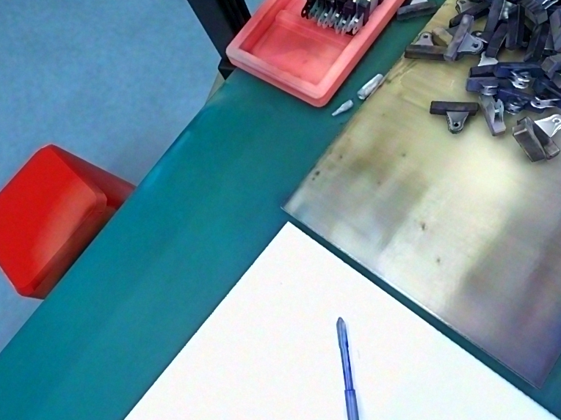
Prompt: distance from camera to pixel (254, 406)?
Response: 487 millimeters

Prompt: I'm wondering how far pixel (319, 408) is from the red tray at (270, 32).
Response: 613 millimeters

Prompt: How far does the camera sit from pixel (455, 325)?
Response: 460 millimeters

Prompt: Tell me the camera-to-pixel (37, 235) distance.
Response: 942 millimeters

